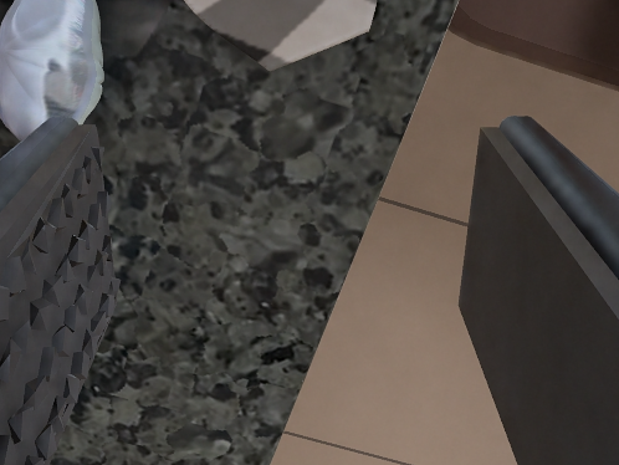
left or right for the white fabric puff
left
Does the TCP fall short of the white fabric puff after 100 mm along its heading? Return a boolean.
False
